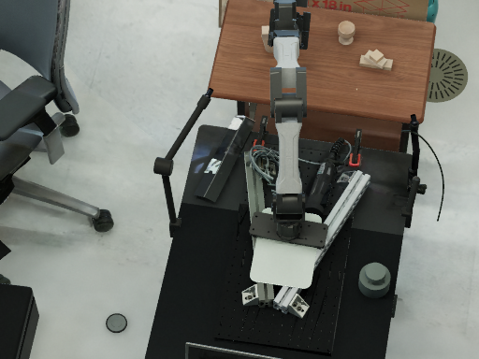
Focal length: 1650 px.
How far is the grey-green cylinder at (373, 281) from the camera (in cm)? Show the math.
Real size ≈ 9.5 cm
Endpoints: (372, 298), (376, 262)
Apparent size = √((376 - 372)² + (298 - 262)²) = 36 px
Distance = focal length · real size / apparent size = 1650 · 9.5 / 36 = 435.4 cm
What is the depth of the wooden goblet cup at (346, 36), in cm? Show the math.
Real size ≈ 7.2 cm
Endpoints: (346, 20), (346, 45)
Apparent size = 45 - 20 = 25 px
Distance = focal length · real size / apparent size = 1650 · 7.2 / 25 = 475.2 cm
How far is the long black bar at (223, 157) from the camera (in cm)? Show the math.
Real size ≈ 6.2 cm
Endpoints: (215, 153), (234, 163)
Apparent size = √((234 - 215)² + (163 - 153)²) = 21 px
Distance = focal length · real size / apparent size = 1650 · 6.2 / 21 = 487.1 cm
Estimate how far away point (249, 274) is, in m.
4.294
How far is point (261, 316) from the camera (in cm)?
422.8
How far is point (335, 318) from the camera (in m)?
4.222
